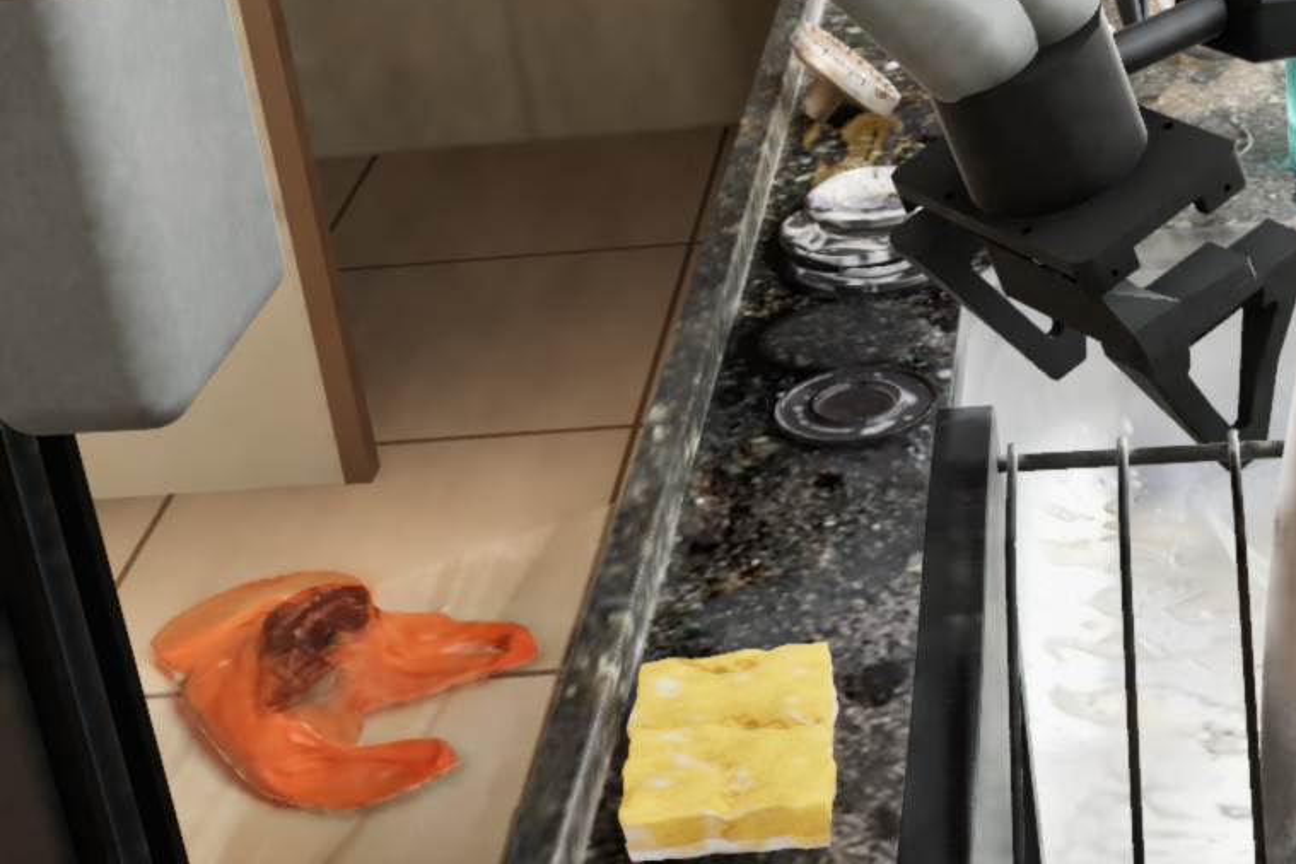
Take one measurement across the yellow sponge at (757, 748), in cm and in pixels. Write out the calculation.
Real size: about 7.1 cm
Edge pixels: (626, 759), (831, 743)
Apparent size = sqrt((831 - 626)^2 + (759 - 743)^2) = 206 px
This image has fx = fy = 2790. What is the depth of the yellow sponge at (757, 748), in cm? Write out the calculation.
Distance = focal length * real size / apparent size = 2790 * 7.1 / 206 = 96.2 cm
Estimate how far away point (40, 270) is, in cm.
117.9
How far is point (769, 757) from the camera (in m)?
0.945
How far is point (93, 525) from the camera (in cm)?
137.6
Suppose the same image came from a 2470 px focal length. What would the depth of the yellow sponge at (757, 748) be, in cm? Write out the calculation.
Distance = focal length * real size / apparent size = 2470 * 7.1 / 206 = 85.1 cm
